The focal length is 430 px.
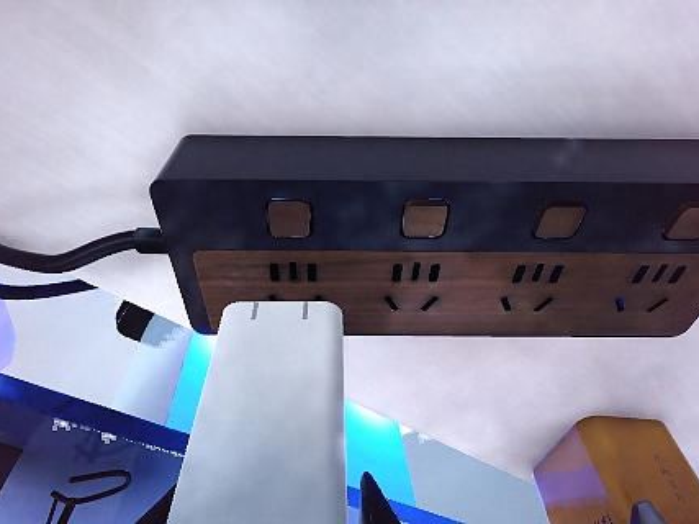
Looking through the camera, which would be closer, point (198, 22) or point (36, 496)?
point (198, 22)

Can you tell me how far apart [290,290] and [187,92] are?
0.073 m

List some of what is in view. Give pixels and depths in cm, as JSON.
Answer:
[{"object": "power strip", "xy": [316, 215], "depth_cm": 13.1}]

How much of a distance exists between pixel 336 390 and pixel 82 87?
0.126 m

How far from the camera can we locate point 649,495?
23.3cm

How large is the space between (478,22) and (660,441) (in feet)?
0.869

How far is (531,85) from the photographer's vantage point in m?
0.139

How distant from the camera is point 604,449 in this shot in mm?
252

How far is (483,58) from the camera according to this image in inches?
5.26

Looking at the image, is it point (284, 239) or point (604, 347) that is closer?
point (284, 239)

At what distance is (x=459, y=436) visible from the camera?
0.283m

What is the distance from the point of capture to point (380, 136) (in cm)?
14.7

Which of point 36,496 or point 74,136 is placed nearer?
point 74,136

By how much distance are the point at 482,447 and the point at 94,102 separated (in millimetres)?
294

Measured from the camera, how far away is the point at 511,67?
0.445 ft

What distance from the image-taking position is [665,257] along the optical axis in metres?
0.145

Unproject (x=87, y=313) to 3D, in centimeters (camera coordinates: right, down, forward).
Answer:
(-79.2, 15.6, 127.2)

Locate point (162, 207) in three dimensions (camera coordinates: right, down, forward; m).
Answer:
(-0.056, -0.017, 0.128)
